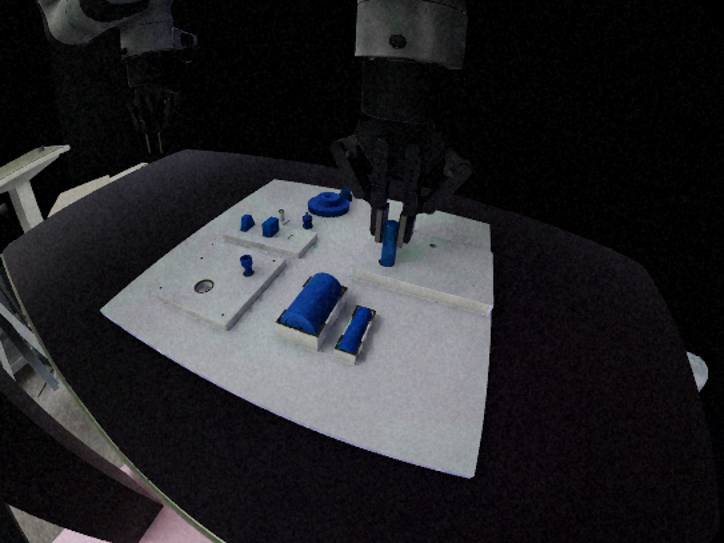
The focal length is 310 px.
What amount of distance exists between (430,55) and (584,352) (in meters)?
0.317

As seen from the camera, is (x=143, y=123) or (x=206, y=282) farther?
(x=143, y=123)

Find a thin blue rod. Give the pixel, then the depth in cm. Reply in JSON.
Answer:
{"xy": [350, 344], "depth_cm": 23.8}

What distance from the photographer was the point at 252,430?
0.192 metres

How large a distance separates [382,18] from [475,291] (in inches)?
10.22

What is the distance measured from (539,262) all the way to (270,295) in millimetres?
365

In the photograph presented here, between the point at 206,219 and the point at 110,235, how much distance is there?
0.173 meters

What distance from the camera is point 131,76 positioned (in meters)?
0.311

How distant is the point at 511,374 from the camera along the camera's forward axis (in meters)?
0.248

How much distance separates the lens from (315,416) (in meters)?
0.201

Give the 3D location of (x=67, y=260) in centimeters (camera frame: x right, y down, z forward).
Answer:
(-44.6, -2.1, 32.1)

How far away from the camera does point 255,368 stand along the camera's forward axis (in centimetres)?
22.7

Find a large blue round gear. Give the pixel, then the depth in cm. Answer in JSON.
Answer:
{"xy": [326, 206], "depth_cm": 43.5}

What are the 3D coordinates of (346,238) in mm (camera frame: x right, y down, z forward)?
(-20, -42, 392)

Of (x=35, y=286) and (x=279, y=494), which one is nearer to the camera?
(x=279, y=494)

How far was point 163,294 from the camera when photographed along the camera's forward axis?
0.270 m

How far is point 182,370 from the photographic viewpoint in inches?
8.74

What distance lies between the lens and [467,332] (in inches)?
10.89

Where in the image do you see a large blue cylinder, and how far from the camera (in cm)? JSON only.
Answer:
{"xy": [318, 304], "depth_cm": 24.9}
